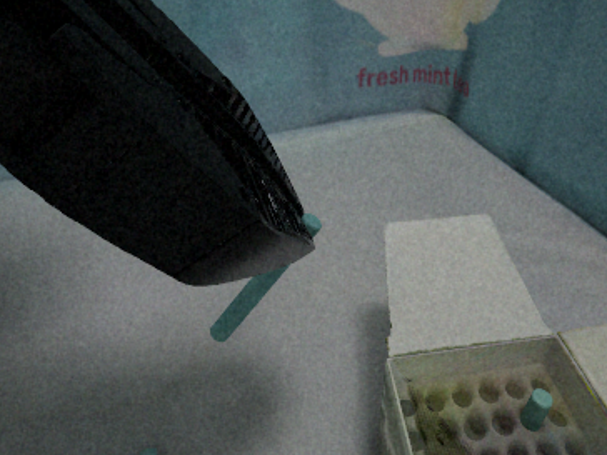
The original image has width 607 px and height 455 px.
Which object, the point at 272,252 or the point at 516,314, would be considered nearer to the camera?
the point at 272,252

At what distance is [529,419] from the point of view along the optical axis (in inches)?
6.71

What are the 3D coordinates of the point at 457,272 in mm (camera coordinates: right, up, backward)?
(78, -21, -205)

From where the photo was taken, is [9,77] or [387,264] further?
[387,264]

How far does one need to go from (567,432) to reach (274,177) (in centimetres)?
15.8

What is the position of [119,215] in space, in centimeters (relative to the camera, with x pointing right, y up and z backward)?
(-3.7, 0.3, -9.2)

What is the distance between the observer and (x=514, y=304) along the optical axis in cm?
19.2

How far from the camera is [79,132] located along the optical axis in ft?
0.26

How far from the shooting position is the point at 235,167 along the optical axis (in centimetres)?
10.7

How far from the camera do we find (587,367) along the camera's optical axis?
16.7 centimetres

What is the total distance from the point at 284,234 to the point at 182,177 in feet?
0.11

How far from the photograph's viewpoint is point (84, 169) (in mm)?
84

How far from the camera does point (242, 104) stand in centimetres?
14.0

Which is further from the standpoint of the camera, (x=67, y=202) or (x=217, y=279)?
(x=217, y=279)

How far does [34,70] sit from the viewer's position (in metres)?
0.07

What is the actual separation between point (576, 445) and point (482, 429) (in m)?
0.04

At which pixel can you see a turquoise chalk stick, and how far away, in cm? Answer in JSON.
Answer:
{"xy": [235, 310], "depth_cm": 17.4}
